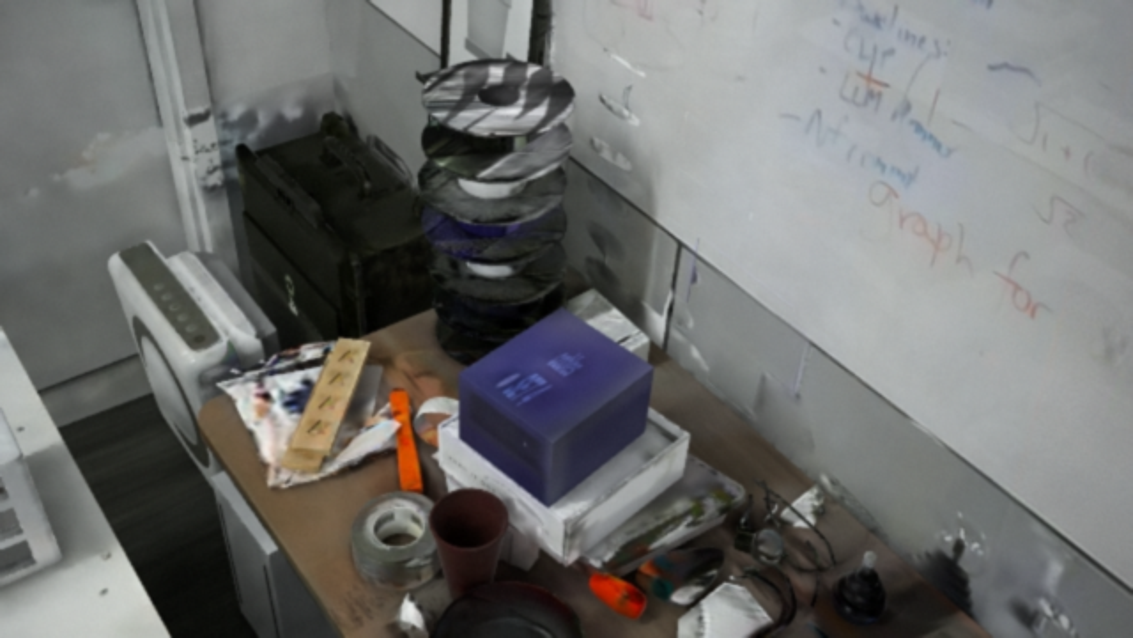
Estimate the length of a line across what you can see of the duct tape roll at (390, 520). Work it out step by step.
True size ≈ 12.3 cm
Edges: (388, 492), (400, 590)
Size in pixels = √((400 − 388)² + (590 − 492)²) = 99 px
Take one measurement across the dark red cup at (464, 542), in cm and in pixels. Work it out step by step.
True size ≈ 8.1 cm
Edges: (437, 550), (506, 530)
Size in pixels = √((506 − 437)² + (550 − 530)²) = 72 px
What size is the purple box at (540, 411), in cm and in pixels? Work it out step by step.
True size ≈ 20.9 cm
Edges: (482, 457), (622, 347)
Size in pixels = √((622 − 482)² + (457 − 347)²) = 178 px
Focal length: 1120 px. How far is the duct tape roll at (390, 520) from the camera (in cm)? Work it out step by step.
Distance = focal length × true size / size in pixels = 1120 × 12.3 / 99 = 139.2 cm
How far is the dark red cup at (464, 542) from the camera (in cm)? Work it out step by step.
Distance = focal length × true size / size in pixels = 1120 × 8.1 / 72 = 126.0 cm
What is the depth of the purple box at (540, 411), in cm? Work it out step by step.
Distance = focal length × true size / size in pixels = 1120 × 20.9 / 178 = 131.5 cm
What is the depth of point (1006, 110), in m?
1.080
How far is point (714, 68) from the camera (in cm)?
139.9
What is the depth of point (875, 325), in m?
1.330
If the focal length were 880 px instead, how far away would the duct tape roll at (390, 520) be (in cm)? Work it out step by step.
Distance = focal length × true size / size in pixels = 880 × 12.3 / 99 = 109.3 cm
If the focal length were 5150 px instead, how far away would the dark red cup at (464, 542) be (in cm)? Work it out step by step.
Distance = focal length × true size / size in pixels = 5150 × 8.1 / 72 = 579.4 cm
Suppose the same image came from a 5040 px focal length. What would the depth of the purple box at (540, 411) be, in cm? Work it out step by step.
Distance = focal length × true size / size in pixels = 5040 × 20.9 / 178 = 591.8 cm
